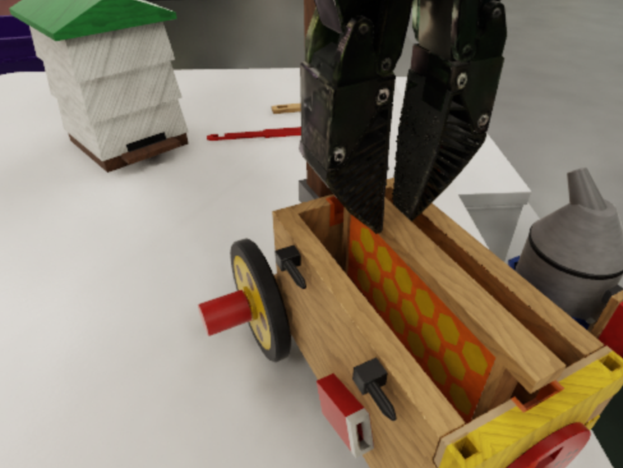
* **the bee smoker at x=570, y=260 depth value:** 0.196 metres
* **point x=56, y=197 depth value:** 0.460 metres
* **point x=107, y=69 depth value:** 0.447 metres
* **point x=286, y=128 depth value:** 0.571 metres
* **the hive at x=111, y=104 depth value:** 0.465 metres
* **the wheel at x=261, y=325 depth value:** 0.287 metres
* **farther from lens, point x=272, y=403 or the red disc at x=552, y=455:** Point x=272, y=403
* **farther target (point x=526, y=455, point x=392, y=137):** Point x=392, y=137
